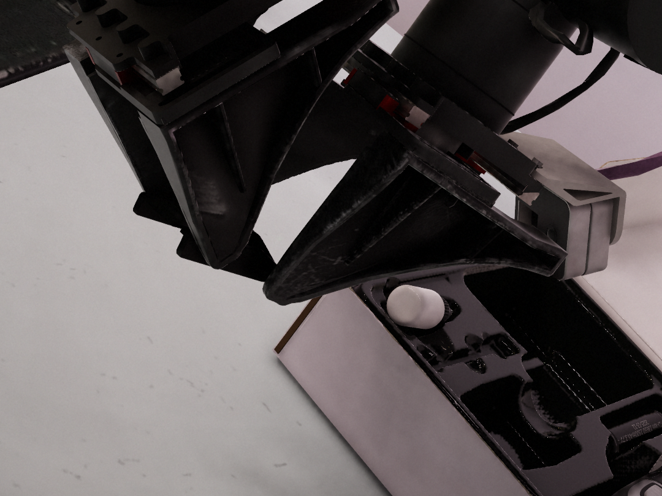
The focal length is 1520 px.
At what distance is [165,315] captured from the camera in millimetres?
737

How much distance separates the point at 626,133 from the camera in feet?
4.00

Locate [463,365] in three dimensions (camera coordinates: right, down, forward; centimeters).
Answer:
(6.5, 5.8, 74.7)

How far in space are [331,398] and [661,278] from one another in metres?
0.30

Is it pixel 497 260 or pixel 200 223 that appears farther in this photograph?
pixel 497 260

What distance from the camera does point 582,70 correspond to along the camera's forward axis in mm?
1219

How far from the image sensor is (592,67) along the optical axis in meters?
1.22

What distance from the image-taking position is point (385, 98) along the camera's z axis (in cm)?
58.2

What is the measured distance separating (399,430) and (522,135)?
150mm

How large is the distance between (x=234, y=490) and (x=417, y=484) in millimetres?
95

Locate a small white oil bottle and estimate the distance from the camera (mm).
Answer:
(412, 299), 737 mm

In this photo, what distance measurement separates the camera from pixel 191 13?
52.4 centimetres

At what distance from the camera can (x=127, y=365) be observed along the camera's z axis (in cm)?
69.1

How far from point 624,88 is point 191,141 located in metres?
0.73

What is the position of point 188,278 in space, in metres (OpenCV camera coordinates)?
(-0.072, 0.016, 0.772)

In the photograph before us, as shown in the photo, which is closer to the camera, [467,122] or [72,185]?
[467,122]

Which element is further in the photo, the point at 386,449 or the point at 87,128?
the point at 87,128

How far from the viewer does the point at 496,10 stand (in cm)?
60.4
